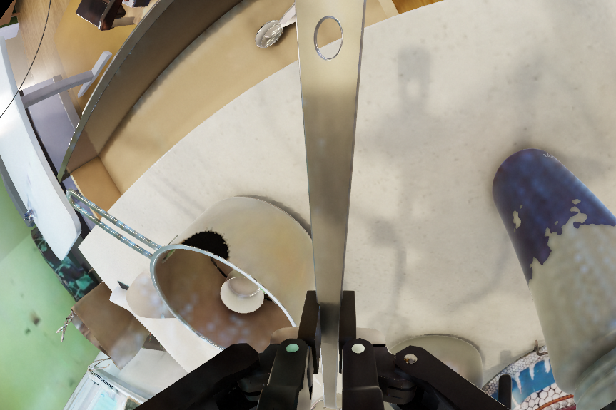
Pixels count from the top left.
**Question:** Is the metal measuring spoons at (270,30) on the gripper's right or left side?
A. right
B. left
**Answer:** B.

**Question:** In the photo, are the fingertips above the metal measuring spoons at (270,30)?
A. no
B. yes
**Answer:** A.

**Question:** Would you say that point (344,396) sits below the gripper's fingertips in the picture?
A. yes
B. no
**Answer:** A.

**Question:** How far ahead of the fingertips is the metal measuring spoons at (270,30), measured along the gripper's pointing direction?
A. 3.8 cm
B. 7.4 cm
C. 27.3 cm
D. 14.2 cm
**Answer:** C.

